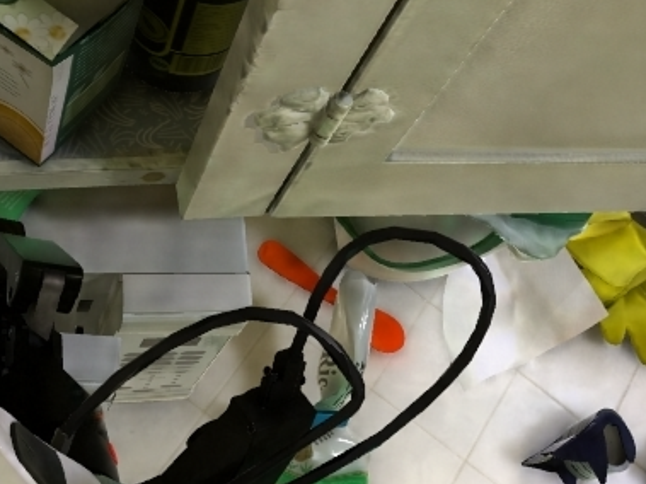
Depth to the spot at (167, 17), please.
A: 315mm
B: 458mm
C: 217mm
D: 666mm
-> B: 458mm
Out of the spot at (527, 341) and the spot at (80, 154), which is closer in?
A: the spot at (527, 341)
B: the spot at (80, 154)
-> B: the spot at (80, 154)
Work out how far the spot at (181, 58) is from the camera's viewpoint.
A: 288mm
B: 486mm
C: 102mm
D: 171mm
-> B: 486mm
